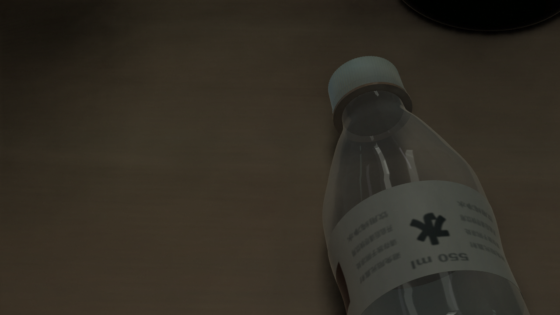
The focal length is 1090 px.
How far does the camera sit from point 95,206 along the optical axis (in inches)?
17.63

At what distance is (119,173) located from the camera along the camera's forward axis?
0.46 metres

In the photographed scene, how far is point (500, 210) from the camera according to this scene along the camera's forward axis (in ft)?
1.42

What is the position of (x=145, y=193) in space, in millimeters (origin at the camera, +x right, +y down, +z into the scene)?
(-56, 15, 451)

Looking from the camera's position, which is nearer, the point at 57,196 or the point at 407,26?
the point at 57,196

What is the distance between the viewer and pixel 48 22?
1.737 feet

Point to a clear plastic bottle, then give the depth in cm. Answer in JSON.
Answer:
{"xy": [411, 207], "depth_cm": 36.0}

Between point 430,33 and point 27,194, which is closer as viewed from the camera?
point 27,194

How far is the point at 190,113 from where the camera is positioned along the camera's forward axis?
18.93 inches

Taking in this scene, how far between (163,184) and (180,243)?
0.108 feet

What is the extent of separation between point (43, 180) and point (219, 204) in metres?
0.08

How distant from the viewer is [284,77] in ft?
1.62

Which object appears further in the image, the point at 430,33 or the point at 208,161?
the point at 430,33

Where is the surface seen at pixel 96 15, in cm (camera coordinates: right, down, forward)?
(-8.9, -6.9, 53.1)

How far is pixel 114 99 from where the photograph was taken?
0.49 m

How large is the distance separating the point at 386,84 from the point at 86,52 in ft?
0.53

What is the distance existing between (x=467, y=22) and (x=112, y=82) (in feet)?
0.54

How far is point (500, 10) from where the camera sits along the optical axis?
19.38 inches
